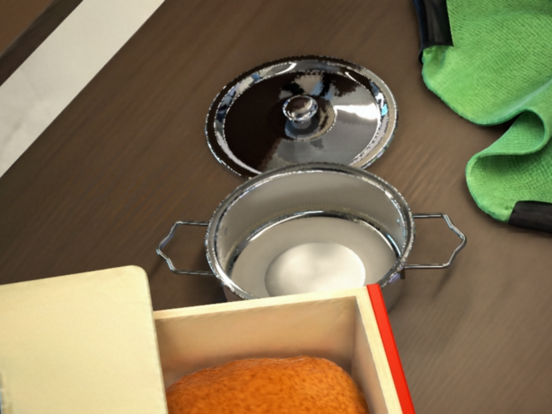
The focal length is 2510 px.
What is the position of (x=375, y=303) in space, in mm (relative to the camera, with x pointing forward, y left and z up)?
(1066, -42, -41)

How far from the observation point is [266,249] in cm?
121.6

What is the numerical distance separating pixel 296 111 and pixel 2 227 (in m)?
0.159

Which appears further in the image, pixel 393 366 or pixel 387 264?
pixel 387 264

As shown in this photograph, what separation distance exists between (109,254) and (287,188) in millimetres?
93

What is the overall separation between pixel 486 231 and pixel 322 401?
0.196m

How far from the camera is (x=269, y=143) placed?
49.80 inches

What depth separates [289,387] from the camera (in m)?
1.051

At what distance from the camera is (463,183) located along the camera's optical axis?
1.237 metres

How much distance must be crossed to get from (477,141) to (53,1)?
23.3cm

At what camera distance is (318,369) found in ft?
3.502

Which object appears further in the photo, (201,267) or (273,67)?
(273,67)

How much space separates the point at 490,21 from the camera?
51.48 inches

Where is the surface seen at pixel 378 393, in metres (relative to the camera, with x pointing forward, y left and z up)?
(1.038, -0.043, -0.077)

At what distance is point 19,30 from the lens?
1.151 meters

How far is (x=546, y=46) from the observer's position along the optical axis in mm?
1299

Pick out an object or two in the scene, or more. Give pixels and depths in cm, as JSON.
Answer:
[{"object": "silver lid", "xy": [270, 98], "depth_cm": 128.9}, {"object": "silver pot", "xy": [314, 244], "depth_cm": 121.4}]

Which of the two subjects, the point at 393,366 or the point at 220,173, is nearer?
the point at 393,366
